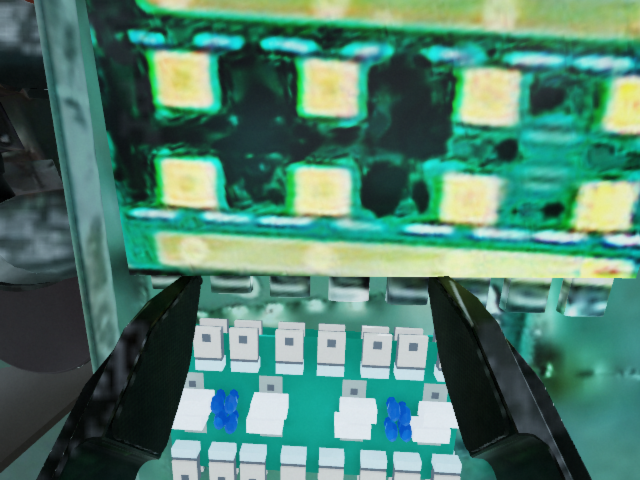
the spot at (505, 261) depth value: 98 millimeters.
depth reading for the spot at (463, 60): 83 millimeters.
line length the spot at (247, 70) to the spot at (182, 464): 208 millimeters.
